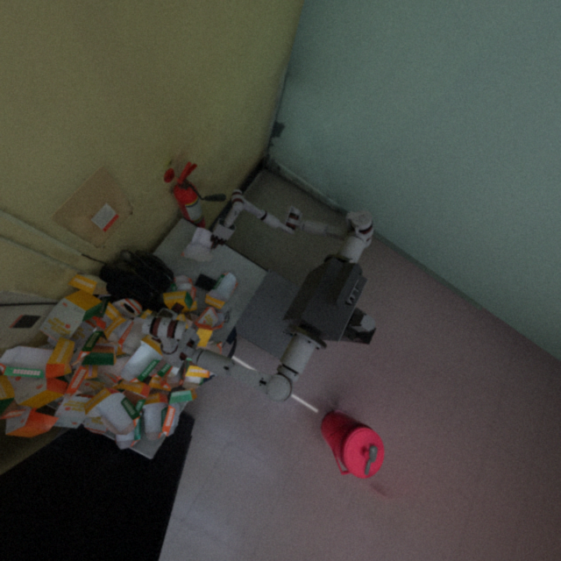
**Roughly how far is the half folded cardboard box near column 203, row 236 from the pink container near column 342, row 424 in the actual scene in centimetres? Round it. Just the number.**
174

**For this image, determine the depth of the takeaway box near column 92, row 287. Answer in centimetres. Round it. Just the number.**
94

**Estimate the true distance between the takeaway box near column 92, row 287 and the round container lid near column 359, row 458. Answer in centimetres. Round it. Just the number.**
193

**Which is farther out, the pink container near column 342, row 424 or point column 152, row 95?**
pink container near column 342, row 424

